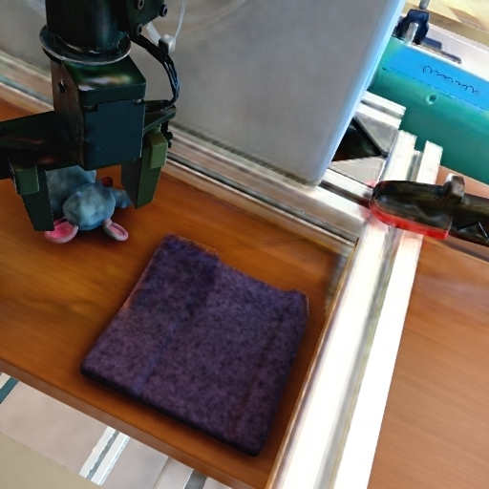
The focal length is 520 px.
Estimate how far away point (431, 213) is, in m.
0.34
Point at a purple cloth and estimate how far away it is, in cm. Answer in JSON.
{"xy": [224, 329], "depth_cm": 30.0}
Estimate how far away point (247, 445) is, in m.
0.26
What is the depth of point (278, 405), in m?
0.29
